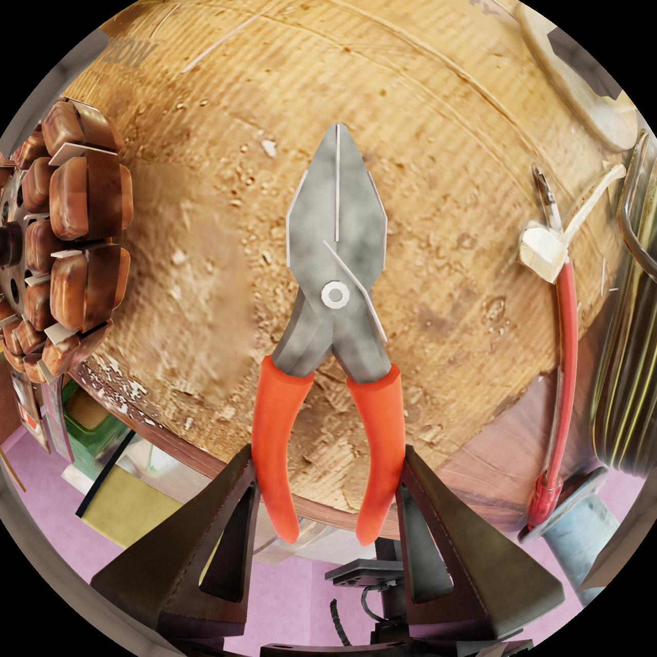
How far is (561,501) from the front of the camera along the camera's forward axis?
15.7 centimetres

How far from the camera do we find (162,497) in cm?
54.8

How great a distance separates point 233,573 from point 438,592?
0.071 m

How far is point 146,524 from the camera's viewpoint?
1.457 feet

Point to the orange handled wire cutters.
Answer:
[324, 232]

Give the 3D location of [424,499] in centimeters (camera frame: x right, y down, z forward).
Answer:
(2.7, 4.8, 5.9)

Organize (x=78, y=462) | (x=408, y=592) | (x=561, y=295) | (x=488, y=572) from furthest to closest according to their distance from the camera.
(x=78, y=462) → (x=561, y=295) → (x=408, y=592) → (x=488, y=572)

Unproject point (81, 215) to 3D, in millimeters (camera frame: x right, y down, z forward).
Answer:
(-72, -33, 47)

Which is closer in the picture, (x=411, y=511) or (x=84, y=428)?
(x=411, y=511)

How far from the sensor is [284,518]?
9.1 cm

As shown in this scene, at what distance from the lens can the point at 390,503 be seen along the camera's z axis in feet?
0.292

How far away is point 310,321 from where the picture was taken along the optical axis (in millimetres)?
63

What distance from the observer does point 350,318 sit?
6.2 cm

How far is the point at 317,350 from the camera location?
6.6 cm

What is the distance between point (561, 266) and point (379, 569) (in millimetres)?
371

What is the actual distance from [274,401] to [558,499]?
0.329 meters

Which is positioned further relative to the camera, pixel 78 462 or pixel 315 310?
pixel 78 462

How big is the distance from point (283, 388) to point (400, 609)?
38.5 cm

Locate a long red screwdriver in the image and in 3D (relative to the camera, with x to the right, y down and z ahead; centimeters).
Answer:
[564,283], at (12.1, -2.3, 9.4)

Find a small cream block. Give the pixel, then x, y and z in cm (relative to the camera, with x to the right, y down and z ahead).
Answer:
(536, 243), at (8.9, -3.7, 8.4)
